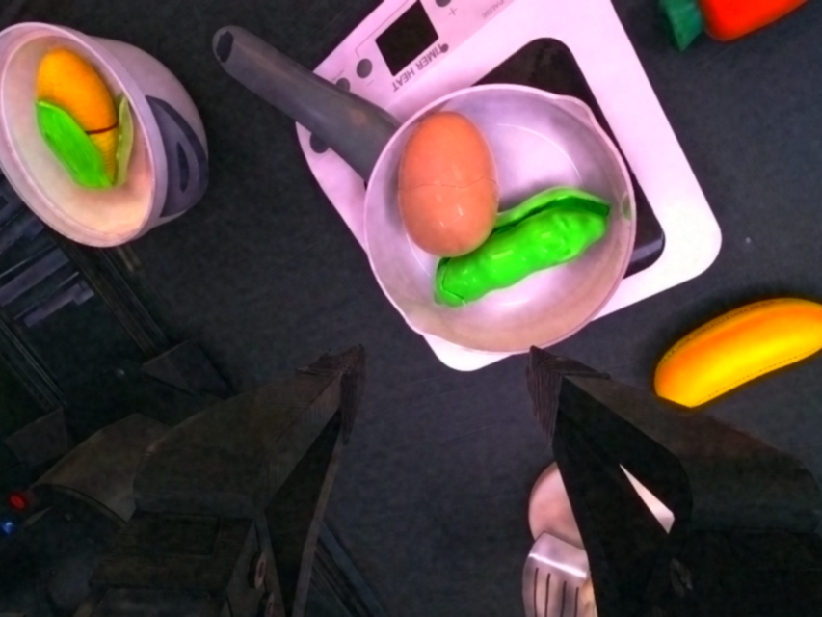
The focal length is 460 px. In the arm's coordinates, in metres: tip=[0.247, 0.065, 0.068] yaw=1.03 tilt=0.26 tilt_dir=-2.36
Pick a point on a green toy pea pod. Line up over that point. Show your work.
Green toy pea pod: pixel (512, 251)
Going straight down, the gripper lands at: (479, 279)
Error right in the picture: about 0.013 m
Error up in the picture: about 0.016 m
Picture right, in the arm's axes = (cos(yaw), sin(yaw)) = (cos(1.03), sin(1.03)) = (0.515, 0.857)
Picture up, in the arm's axes = (-sin(yaw), cos(yaw)) = (-0.857, 0.515)
Move = error right * picture right + error up * picture up = 0.013 * (0.515, 0.857) + 0.016 * (-0.857, 0.515) = (-0.007, 0.019) m
New position = tip + move = (0.247, 0.065) + (-0.007, 0.019) = (0.240, 0.084) m
Length of the move = sqrt((-0.007)^2 + 0.019^2) = 0.02025 m
Lined up to begin with (within 0.02 m)? 0.02025 >= 0.02, so no
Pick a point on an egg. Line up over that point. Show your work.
Egg: pixel (455, 189)
Going straight down, the gripper lands at: (479, 279)
Error right in the picture: about -0.010 m
Error up in the picture: about 0.043 m
Picture right, in the arm's axes = (cos(yaw), sin(yaw)) = (cos(1.03), sin(1.03)) = (0.515, 0.857)
Picture up, in the arm's axes = (-sin(yaw), cos(yaw)) = (-0.857, 0.515)
Move = error right * picture right + error up * picture up = -0.010 * (0.515, 0.857) + 0.043 * (-0.857, 0.515) = (-0.042, 0.014) m
New position = tip + move = (0.247, 0.065) + (-0.042, 0.014) = (0.205, 0.079) m
Length of the move = sqrt((-0.042)^2 + 0.014^2) = 0.044 m
Lined up to begin with (within 0.02 m)? 0.044 >= 0.02, so no
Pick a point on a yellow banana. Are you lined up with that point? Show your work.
Yellow banana: pixel (733, 350)
Going straight down, the gripper lands at: (479, 279)
Error right in the picture: about 0.121 m
Error up in the picture: about -0.035 m
Picture right, in the arm's axes = (cos(yaw), sin(yaw)) = (cos(1.03), sin(1.03)) = (0.515, 0.857)
Picture up, in the arm's axes = (-sin(yaw), cos(yaw)) = (-0.857, 0.515)
Move = error right * picture right + error up * picture up = 0.121 * (0.515, 0.857) + (-0.035) * (-0.857, 0.515) = (0.092, 0.086) m
New position = tip + move = (0.247, 0.065) + (0.092, 0.086) = (0.339, 0.151) m
Length of the move = sqrt(0.092^2 + 0.086^2) = 0.126 m
Lined up (within 0.02 m)? 0.126 >= 0.02, so no
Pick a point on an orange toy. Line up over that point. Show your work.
Orange toy: pixel (66, 81)
Going straight down, the gripper lands at: (479, 279)
Error right in the picture: about -0.241 m
Error up in the picture: about 0.079 m
Picture right, in the arm's axes = (cos(yaw), sin(yaw)) = (cos(1.03), sin(1.03)) = (0.515, 0.857)
Picture up, in the arm's axes = (-sin(yaw), cos(yaw)) = (-0.857, 0.515)
Move = error right * picture right + error up * picture up = -0.241 * (0.515, 0.857) + 0.079 * (-0.857, 0.515) = (-0.192, -0.166) m
New position = tip + move = (0.247, 0.065) + (-0.192, -0.166) = (0.055, -0.101) m
Length of the move = sqrt((-0.192)^2 + (-0.166)^2) = 0.254 m
Lined up to begin with (within 0.02 m)? 0.254 >= 0.02, so no
